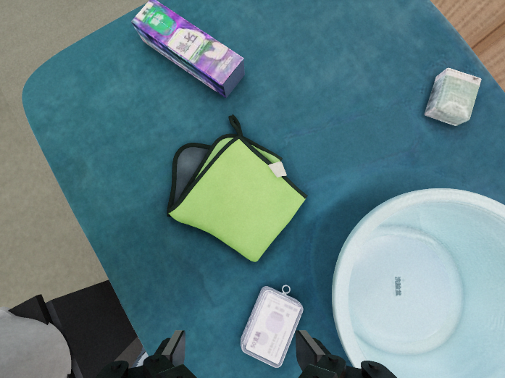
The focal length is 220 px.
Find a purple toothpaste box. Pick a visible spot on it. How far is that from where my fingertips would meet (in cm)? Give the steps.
Where the fingertips would meet: pixel (240, 341), depth ≈ 16.8 cm
Purple toothpaste box: pixel (211, 64), depth ≈ 33.6 cm
Forward = object depth - fingertip depth = 33.6 - 16.8 = 16.8 cm
Right of the fingertips ≈ -3.6 cm
Down from the fingertips ≈ -31.6 cm
Total distance = √(forward² + right² + down²) = √(16.8² + (-3.6)² + (-31.6)²) = 36.0 cm
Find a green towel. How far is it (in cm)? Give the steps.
Position in the image: (242, 175)
Edge pixels: (179, 148), (281, 231)
Apparent size = √((281 - 179)² + (231 - 148)²) = 132 px
Actual size ≈ 20.3 cm
Distance = focal length × actual size / apparent size = 220 × 20.3 / 132 = 33.8 cm
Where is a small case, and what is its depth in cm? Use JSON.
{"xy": [266, 321], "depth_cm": 30.7}
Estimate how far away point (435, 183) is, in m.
0.351
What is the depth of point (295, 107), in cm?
37.0
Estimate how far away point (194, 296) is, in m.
0.338
